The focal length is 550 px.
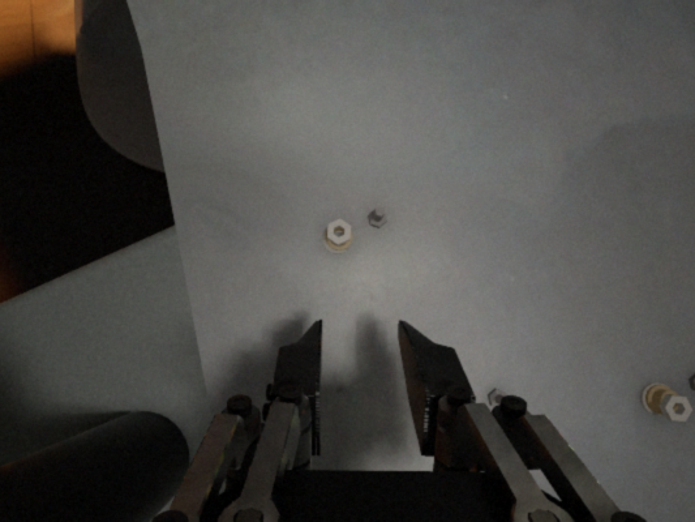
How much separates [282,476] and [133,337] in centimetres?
70.2

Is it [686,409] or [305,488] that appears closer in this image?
[305,488]

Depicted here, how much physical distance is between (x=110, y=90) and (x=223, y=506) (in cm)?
86.2

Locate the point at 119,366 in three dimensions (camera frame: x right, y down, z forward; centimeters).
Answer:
(-31.5, 14.5, 74.6)

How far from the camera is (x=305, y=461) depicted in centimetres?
14.3

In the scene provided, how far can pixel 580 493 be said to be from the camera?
104 millimetres

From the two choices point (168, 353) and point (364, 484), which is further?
point (168, 353)

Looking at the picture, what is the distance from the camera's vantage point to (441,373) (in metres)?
0.157

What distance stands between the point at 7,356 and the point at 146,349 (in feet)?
0.636

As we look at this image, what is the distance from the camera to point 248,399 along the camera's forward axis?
13.5cm

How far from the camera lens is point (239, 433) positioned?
0.405ft

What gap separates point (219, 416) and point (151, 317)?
0.679 meters

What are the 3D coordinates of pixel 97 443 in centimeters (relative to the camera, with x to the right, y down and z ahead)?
(-25.4, 18.5, 54.7)

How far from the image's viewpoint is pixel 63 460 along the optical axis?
476mm

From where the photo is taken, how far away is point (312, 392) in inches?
5.80

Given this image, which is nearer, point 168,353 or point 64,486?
point 64,486

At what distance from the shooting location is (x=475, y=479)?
11.6 cm
